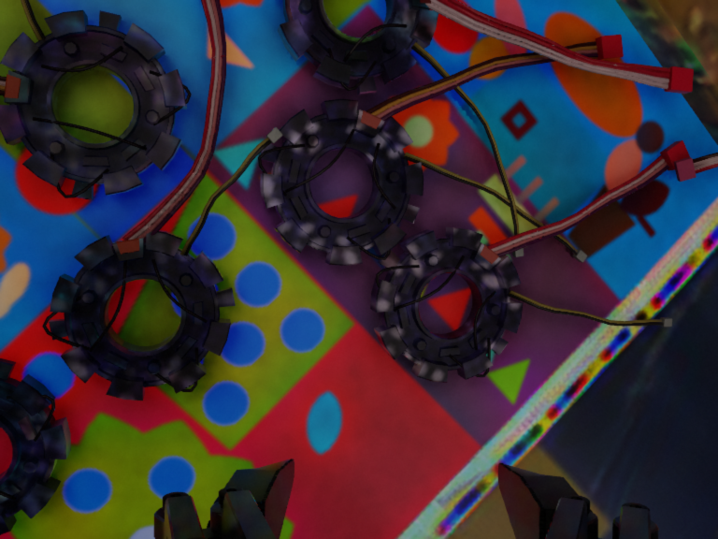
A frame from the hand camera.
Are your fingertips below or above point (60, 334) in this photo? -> Below.
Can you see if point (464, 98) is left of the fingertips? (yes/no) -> No.
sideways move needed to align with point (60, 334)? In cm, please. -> 12.3 cm left.
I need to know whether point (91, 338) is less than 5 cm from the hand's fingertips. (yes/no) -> No.
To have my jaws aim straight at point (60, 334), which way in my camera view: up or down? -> Up.
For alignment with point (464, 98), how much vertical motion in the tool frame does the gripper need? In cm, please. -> 13.7 cm up.
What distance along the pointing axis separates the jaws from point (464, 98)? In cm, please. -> Roughly 3.8 cm.
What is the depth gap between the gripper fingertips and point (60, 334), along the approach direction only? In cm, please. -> Roughly 1.0 cm.
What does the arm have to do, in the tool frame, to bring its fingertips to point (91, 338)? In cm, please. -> 11.2 cm left, 4.4 cm up, 1.0 cm forward.
